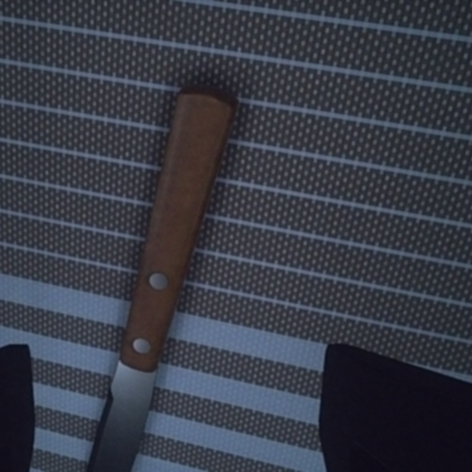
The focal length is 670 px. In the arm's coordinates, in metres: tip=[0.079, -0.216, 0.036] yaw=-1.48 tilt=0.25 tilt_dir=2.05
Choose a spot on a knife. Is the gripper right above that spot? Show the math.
Knife: at (182, 214)
Spot straight below the gripper: (262, 139)
Offset right in the image ≈ -0.021 m
Offset up in the image ≈ -0.021 m
Image right, in the arm's axes = (cos(yaw), sin(yaw)) = (cos(-1.48), sin(-1.48)) = (0.091, -0.996)
Image up, in the arm's axes = (-sin(yaw), cos(yaw)) = (0.996, 0.091)
Move = offset right × image right + offset up × image up = -0.021 × (0.091, -0.996) + (-0.021) × (0.996, 0.091) = (-0.023, 0.019) m
Goal = tip + move = (0.079, -0.216) + (-0.023, 0.019) = (0.056, -0.197) m
Length of the move = √((-0.023)² + 0.019²) = 0.030 m
Lined up (within 0.02 m)? 0.030 ≥ 0.02, so no
